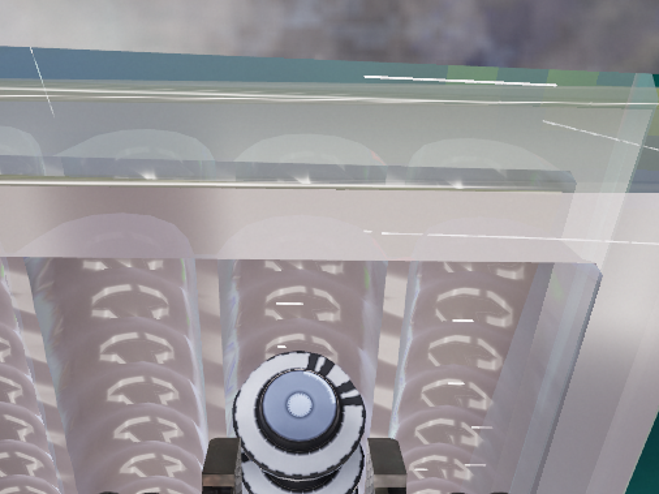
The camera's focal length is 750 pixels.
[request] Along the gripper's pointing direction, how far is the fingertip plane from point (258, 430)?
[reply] 4 cm.
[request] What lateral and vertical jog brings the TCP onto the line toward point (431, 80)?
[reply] 3 cm to the right / 10 cm up.
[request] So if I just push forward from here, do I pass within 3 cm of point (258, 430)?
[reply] Yes.
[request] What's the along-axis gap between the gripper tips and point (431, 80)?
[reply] 4 cm.
